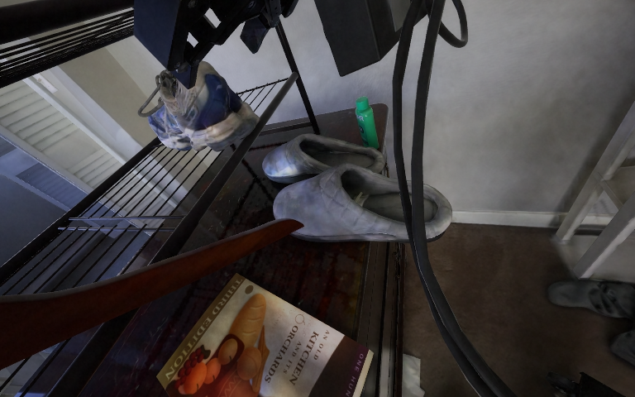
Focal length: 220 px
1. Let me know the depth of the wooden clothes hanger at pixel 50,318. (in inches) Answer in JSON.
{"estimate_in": 5.1}
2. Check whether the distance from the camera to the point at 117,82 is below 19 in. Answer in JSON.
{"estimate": false}
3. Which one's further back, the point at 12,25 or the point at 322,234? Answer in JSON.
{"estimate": "point at 322,234"}
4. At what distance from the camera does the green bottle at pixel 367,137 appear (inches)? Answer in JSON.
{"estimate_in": 16.5}
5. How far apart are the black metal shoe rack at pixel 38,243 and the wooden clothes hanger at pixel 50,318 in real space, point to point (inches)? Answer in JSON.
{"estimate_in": 12.1}
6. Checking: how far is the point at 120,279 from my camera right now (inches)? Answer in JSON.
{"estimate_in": 5.9}
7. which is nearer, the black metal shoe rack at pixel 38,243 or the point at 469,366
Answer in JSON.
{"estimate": "point at 469,366"}
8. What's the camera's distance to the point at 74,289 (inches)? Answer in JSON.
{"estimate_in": 5.5}
